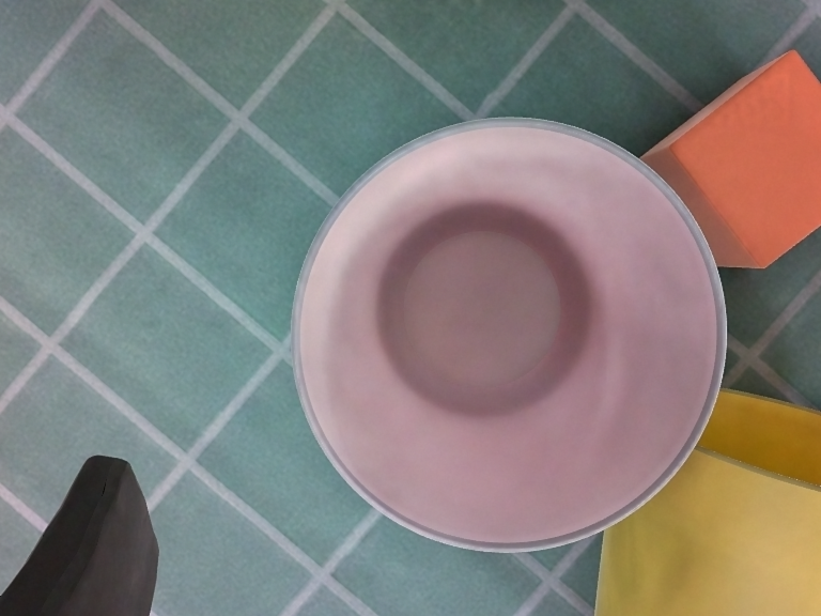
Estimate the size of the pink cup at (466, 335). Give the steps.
Physical span: about 7.7 cm
Opposite edges: (290, 335), (726, 335)
Span in pixels = 726 - 290 = 436 px
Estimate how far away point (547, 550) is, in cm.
25.4
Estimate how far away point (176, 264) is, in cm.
25.1
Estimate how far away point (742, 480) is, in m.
0.182
